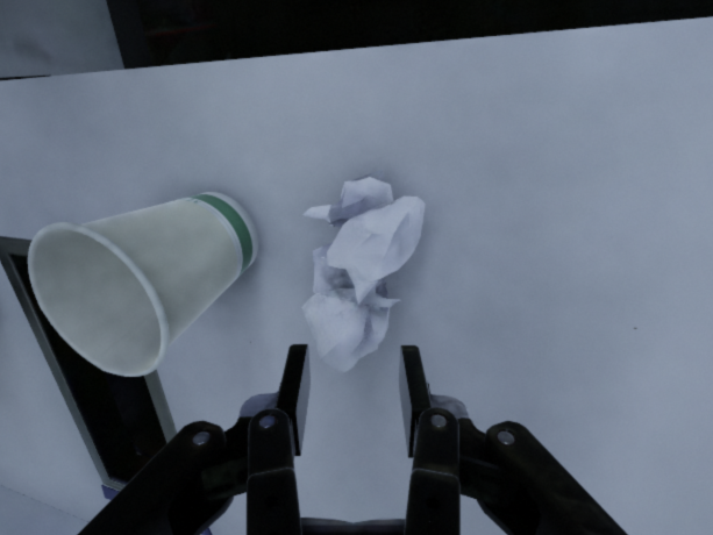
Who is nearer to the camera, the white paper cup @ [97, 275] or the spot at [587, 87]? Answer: The spot at [587, 87].
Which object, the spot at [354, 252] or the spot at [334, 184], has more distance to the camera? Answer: The spot at [334, 184] is the more distant one.
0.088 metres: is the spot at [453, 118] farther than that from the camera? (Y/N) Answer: Y
